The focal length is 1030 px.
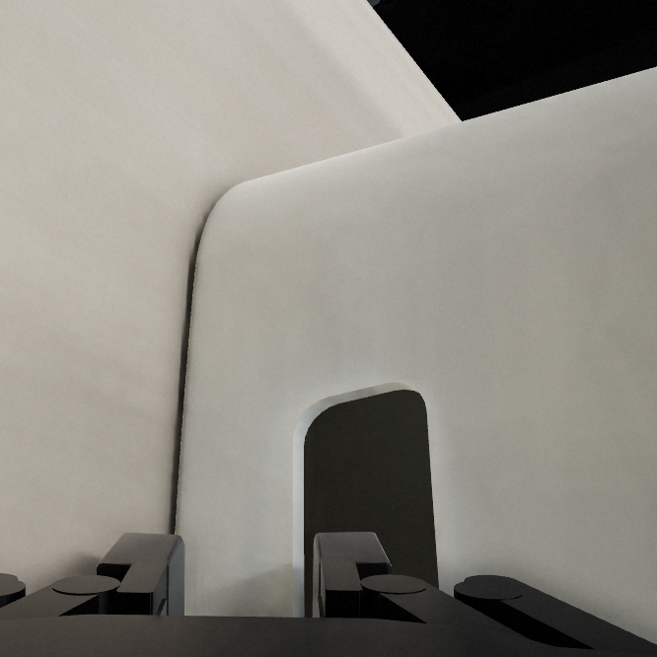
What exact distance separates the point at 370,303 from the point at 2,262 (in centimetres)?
5.5

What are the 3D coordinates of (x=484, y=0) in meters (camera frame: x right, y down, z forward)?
(0.230, -0.483, 1.516)

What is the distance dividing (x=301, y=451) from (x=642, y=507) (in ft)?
0.165

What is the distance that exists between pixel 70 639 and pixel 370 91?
0.224 meters

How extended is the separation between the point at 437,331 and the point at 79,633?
8.1 cm

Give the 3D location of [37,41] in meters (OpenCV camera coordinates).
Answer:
(-0.045, -0.045, 0.158)

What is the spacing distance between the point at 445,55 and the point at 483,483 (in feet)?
5.118

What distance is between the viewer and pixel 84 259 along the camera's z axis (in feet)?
0.507

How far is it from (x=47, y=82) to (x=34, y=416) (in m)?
0.054

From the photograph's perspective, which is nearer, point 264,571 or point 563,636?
point 563,636

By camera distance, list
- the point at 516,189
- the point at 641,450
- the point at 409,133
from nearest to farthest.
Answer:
the point at 641,450
the point at 516,189
the point at 409,133

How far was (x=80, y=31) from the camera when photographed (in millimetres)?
169

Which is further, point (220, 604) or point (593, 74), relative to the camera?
point (593, 74)

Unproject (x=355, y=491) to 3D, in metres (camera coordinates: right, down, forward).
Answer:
(0.006, 0.034, 0.215)

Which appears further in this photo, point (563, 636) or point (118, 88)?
point (118, 88)

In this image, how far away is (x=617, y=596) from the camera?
0.407 feet

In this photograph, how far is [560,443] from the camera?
135 millimetres

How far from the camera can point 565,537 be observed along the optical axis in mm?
130

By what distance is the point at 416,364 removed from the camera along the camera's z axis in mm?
149

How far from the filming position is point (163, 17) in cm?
19.4

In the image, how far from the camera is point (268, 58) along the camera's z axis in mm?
231

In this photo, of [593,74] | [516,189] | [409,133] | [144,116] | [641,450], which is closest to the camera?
[641,450]

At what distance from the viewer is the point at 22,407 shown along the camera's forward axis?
0.444 feet
